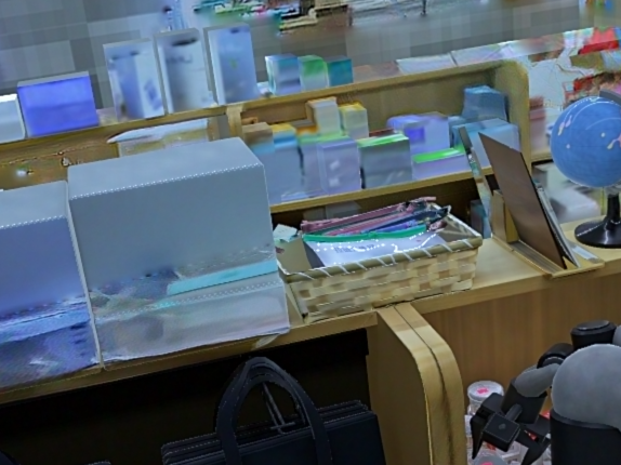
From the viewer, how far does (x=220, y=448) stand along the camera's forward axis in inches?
54.28

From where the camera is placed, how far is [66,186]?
138.5cm

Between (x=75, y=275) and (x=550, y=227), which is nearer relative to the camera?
(x=75, y=275)

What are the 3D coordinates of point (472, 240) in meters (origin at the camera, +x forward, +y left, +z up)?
(1.409, -0.243, -0.012)

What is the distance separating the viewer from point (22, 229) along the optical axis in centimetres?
122.1

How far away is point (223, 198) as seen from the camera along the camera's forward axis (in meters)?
1.287

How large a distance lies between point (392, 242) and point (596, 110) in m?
0.379

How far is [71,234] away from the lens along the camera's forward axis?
124.8 centimetres

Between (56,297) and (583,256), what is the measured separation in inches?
31.99

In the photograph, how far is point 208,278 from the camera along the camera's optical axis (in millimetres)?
1317

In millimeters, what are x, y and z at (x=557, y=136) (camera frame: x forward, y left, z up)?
(1506, -394, 152)

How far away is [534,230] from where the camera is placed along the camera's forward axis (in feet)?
4.879

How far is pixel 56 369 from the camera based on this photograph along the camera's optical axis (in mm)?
1291

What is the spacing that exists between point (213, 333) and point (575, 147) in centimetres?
63.5

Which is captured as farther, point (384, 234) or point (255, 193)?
point (384, 234)

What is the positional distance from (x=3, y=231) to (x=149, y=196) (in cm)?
19.7
